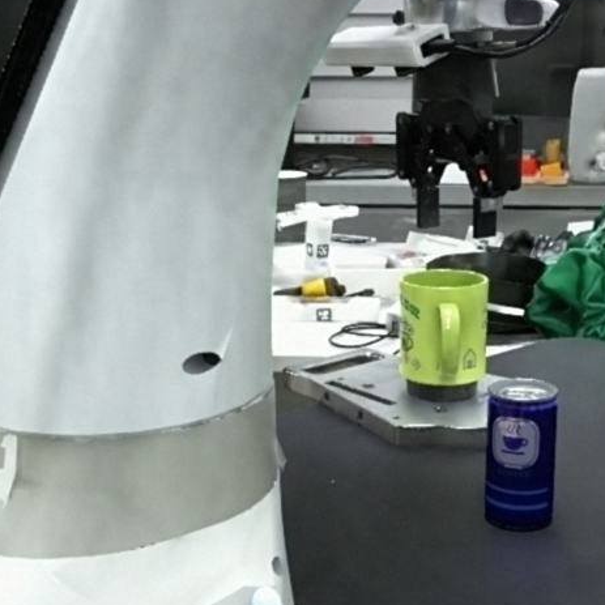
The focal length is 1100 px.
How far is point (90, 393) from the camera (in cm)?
33.2
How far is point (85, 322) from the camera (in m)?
0.326
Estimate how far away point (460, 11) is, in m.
0.891
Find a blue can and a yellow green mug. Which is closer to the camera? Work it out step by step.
Blue can: at (512, 430), depth: about 80.8 cm
Yellow green mug: at (437, 348), depth: about 103.8 cm
Compare the depths: 80.8 < 103.8
Answer: blue can
